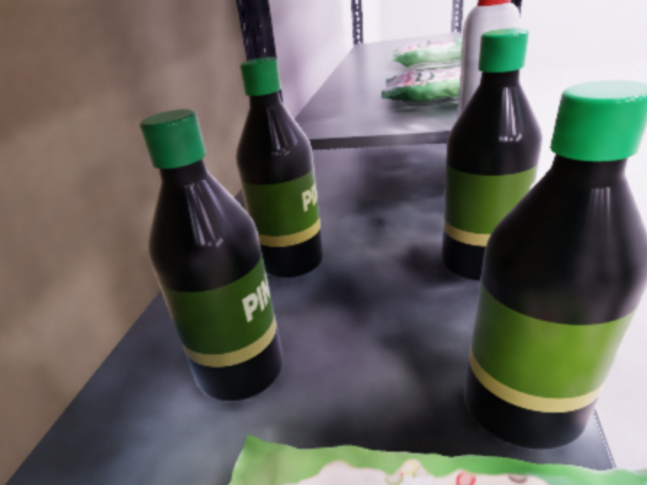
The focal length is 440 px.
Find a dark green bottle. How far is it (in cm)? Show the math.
Pixel: (290, 249)
Edges: (264, 94), (293, 276)
Size in pixels = sqrt((293 - 264)^2 + (276 - 94)^2) = 184 px
Real size ≈ 17.2 cm
Depth = focal length * real size / size in pixels = 440 * 17.2 / 184 = 41.1 cm
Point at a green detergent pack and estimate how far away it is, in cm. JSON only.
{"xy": [437, 80], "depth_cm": 87.5}
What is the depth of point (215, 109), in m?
0.60
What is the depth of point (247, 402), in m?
0.33
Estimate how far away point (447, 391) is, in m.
0.31
